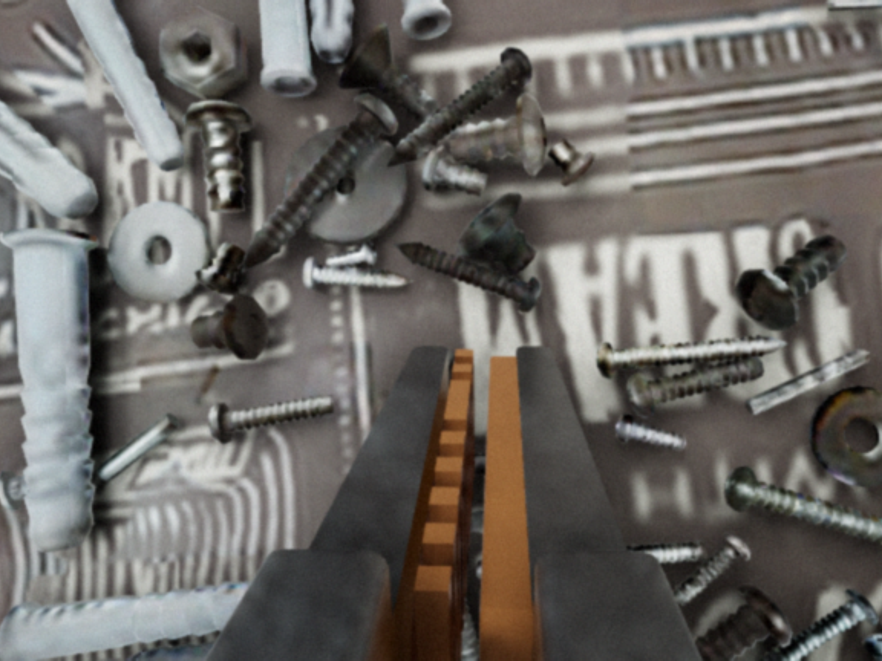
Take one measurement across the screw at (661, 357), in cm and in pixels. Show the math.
Real size ~ 2.3 cm
Edges: (596, 361), (773, 352)
Size in pixels = sqrt((773 - 596)**2 + (361 - 352)**2) = 177 px
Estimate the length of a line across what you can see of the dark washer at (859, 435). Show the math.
Real size ~ 1.3 cm
Edges: (843, 483), (875, 388)
Size in pixels = sqrt((875 - 843)**2 + (483 - 388)**2) = 100 px
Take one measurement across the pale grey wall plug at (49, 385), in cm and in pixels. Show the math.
Real size ~ 3.9 cm
Edges: (49, 229), (49, 552)
Size in pixels = 552 - 229 = 323 px
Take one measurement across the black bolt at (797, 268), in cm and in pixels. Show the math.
Real size ~ 1.5 cm
Edges: (747, 319), (831, 235)
Size in pixels = sqrt((831 - 747)**2 + (319 - 235)**2) = 119 px
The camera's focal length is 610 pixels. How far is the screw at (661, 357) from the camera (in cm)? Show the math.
Depth = focal length * real size / size in pixels = 610 * 2.3 / 177 = 7.9 cm
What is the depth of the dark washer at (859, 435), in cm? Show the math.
Depth = focal length * real size / size in pixels = 610 * 1.3 / 100 = 7.9 cm
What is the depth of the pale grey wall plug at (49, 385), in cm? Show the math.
Depth = focal length * real size / size in pixels = 610 * 3.9 / 323 = 7.4 cm
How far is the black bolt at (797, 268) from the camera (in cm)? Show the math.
Depth = focal length * real size / size in pixels = 610 * 1.5 / 119 = 7.7 cm
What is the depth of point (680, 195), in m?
0.083
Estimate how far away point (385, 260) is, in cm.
8.3
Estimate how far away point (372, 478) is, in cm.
4.6
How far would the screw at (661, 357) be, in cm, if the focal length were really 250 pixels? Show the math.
Depth = focal length * real size / size in pixels = 250 * 2.3 / 177 = 3.2 cm
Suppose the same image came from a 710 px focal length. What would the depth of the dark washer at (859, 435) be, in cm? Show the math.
Depth = focal length * real size / size in pixels = 710 * 1.3 / 100 = 9.2 cm
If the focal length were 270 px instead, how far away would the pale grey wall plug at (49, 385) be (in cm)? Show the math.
Depth = focal length * real size / size in pixels = 270 * 3.9 / 323 = 3.3 cm
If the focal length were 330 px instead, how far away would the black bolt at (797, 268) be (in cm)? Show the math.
Depth = focal length * real size / size in pixels = 330 * 1.5 / 119 = 4.2 cm
